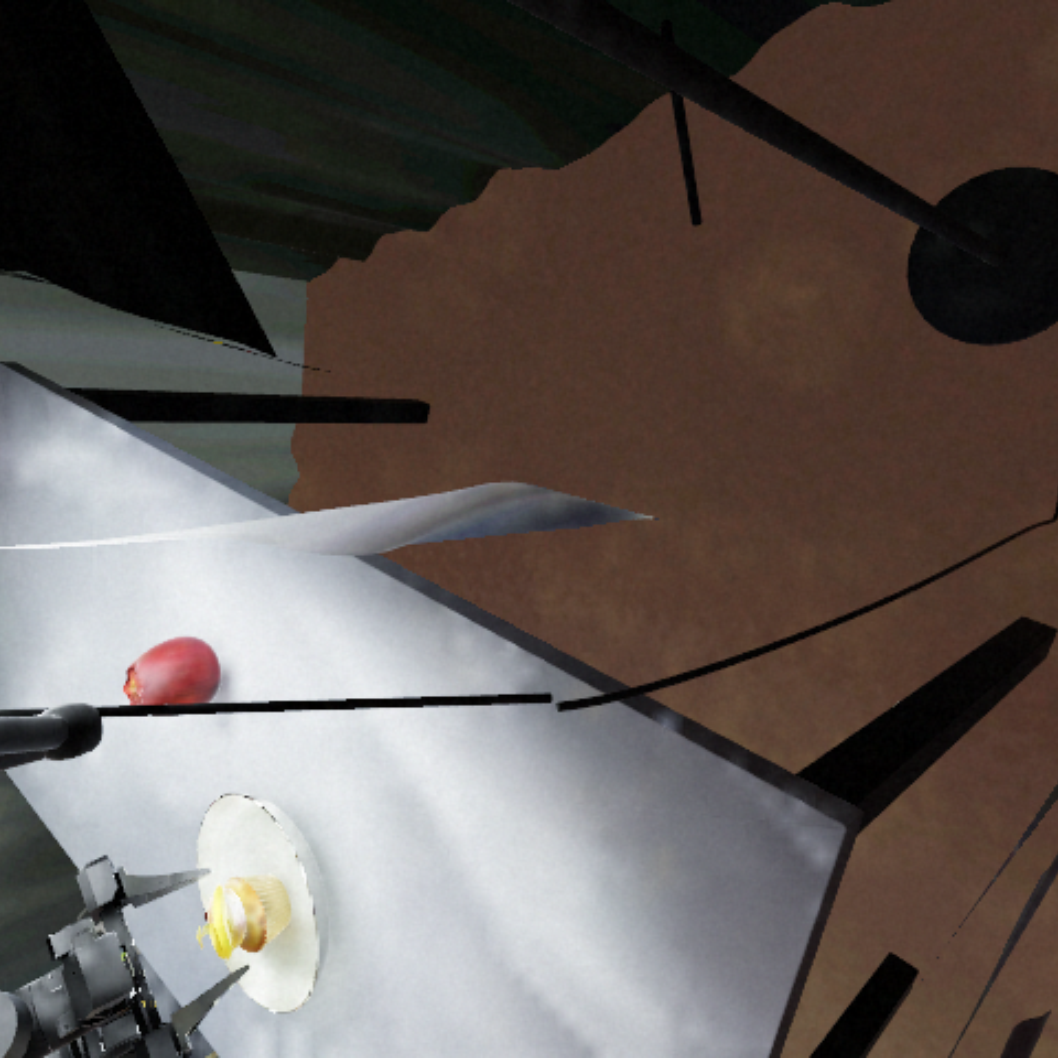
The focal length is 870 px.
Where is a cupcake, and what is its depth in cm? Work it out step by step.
Pixel: (245, 924)
Edges: (216, 889), (268, 942)
Span in pixels = sqrt((268 - 216)^2 + (942 - 889)^2) = 74 px
Physical span: about 6.6 cm
Depth = focal length * physical span / span in pixels = 870 * 6.6 / 74 = 77.6 cm
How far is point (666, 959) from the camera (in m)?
0.520
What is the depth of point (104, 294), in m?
0.689
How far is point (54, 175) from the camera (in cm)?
63.3
